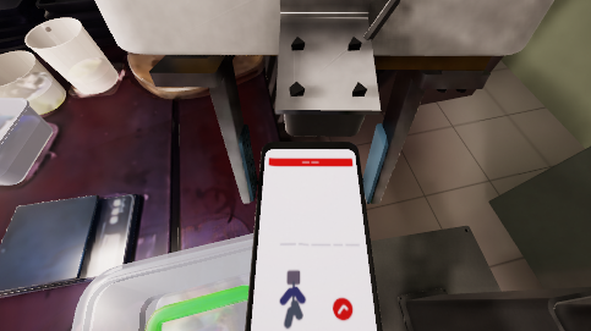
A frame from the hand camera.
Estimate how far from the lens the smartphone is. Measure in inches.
5.8 inches
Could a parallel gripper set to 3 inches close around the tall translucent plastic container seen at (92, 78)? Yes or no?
no
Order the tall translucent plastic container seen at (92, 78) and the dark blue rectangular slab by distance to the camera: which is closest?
the dark blue rectangular slab
